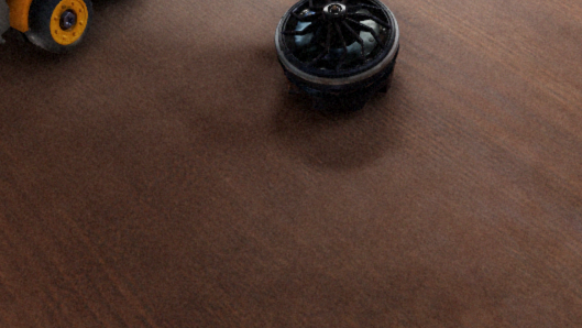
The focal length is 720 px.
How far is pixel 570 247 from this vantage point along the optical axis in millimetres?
257

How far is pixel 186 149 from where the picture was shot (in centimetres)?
30.0

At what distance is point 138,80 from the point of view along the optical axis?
324 millimetres

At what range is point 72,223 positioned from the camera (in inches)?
11.24

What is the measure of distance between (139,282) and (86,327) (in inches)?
0.93

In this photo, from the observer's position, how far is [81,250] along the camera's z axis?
0.28 metres

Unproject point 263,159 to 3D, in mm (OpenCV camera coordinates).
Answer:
(-11, -2, 293)

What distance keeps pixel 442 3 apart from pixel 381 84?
6.5cm

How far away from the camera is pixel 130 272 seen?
0.888 feet

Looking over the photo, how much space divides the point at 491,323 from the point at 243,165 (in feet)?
0.37

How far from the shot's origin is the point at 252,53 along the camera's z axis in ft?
1.07

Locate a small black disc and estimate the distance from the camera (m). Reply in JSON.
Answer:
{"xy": [324, 62], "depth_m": 0.286}

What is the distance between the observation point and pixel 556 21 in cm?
31.9

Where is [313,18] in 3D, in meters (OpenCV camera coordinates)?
(0.009, -0.059, 0.292)
